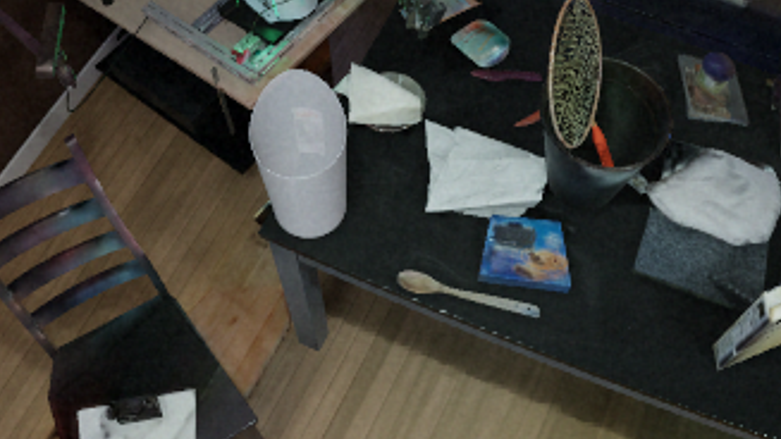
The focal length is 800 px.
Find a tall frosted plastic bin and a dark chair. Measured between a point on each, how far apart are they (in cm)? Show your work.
Tall frosted plastic bin: at (285, 149), depth ~ 175.3 cm
Dark chair: at (123, 356), depth ~ 194.7 cm
Difference in the image plane ~ 68.0 cm
Depth difference = 194.7 - 175.3 = 19.4 cm
Distance = sqrt(difference in the image plane**2 + depth difference**2) = sqrt(68.0**2 + 19.4**2) = 70.7 cm
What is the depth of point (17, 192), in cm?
165.2
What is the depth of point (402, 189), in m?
1.798
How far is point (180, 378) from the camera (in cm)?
189.9
